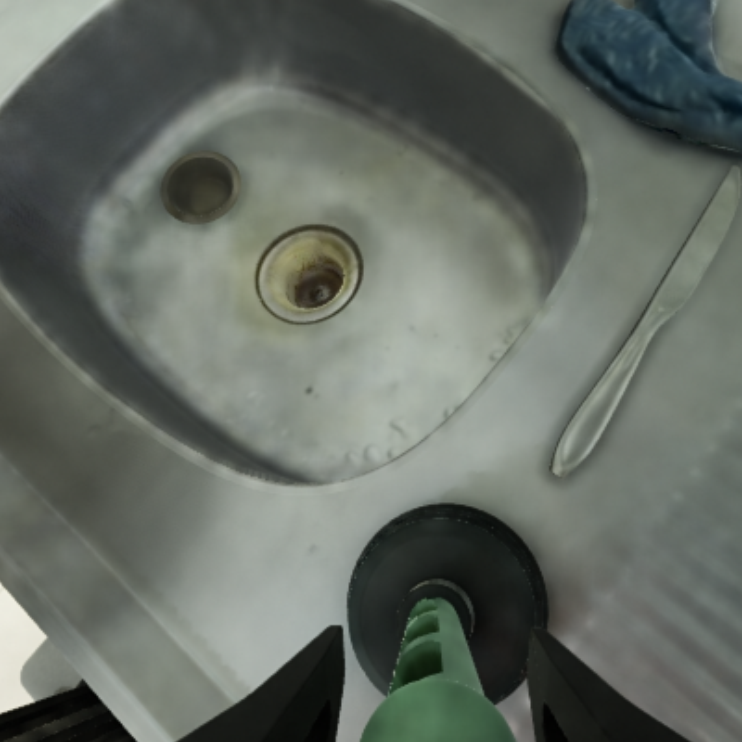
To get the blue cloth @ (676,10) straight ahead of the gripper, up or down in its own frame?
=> up
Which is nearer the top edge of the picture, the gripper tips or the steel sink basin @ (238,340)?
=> the steel sink basin @ (238,340)
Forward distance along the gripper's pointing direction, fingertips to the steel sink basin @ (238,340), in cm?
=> 30.9 cm
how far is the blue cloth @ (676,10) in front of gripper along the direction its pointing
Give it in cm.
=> 25.1 cm
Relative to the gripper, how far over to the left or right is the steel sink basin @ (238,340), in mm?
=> 161 mm left
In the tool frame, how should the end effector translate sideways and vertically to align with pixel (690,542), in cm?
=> 12.0 cm right; 3.9 cm down
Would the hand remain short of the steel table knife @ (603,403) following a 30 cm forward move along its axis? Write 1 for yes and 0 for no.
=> 0
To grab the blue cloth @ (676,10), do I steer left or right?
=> right
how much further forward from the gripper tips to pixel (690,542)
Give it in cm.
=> 11.4 cm
